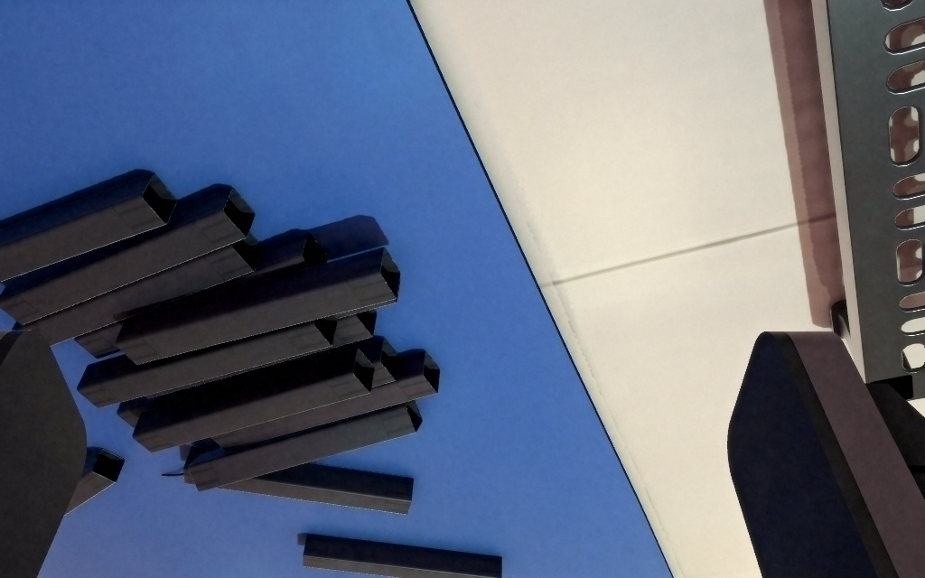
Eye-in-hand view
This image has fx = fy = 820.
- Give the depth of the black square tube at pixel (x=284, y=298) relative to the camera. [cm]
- approximately 43.6 cm
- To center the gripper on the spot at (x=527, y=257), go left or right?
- right
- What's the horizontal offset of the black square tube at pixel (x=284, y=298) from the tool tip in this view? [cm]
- left 8.8 cm
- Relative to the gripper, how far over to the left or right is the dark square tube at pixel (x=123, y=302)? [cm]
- left 18.9 cm
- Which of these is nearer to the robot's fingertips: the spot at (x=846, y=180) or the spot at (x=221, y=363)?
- the spot at (x=846, y=180)
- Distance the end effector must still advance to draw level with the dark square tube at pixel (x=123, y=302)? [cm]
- approximately 29.2 cm
